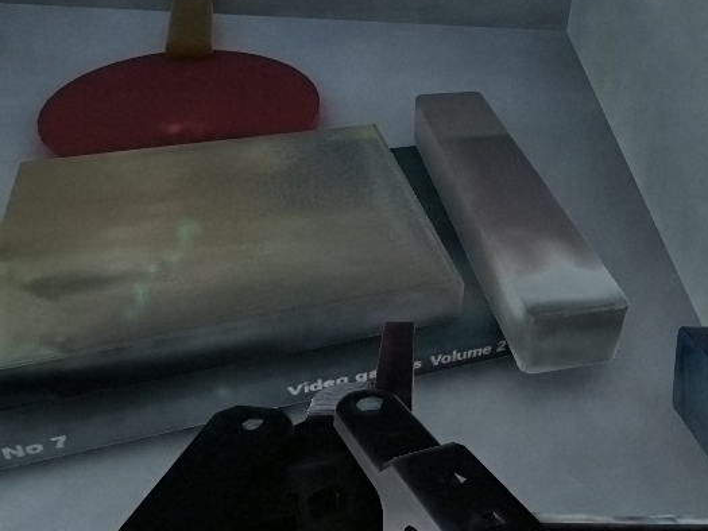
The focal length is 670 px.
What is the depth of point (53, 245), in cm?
23.3
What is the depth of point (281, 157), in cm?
29.0
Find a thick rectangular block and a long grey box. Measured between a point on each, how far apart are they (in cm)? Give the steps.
Thick rectangular block: at (104, 291), depth ≈ 21.5 cm
Long grey box: at (500, 206), depth ≈ 25.0 cm
Difference across the image ≈ 13.3 cm
Depth difference = 25.0 − 21.5 = 3.5 cm
Total distance = √(difference across the image² + depth difference²) = √(13.3² + 3.5²) = 13.8 cm
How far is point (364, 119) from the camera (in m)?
0.39
